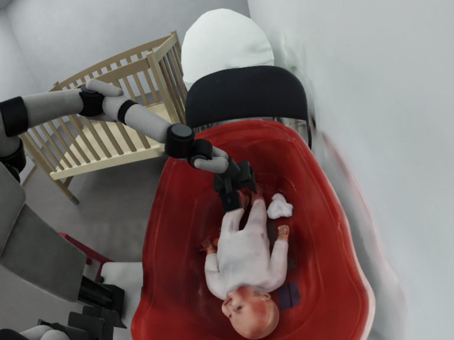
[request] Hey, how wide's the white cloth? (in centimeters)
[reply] 7.2 cm
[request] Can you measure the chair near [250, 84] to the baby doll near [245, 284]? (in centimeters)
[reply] 63.1 cm
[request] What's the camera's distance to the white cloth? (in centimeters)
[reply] 67.4 cm
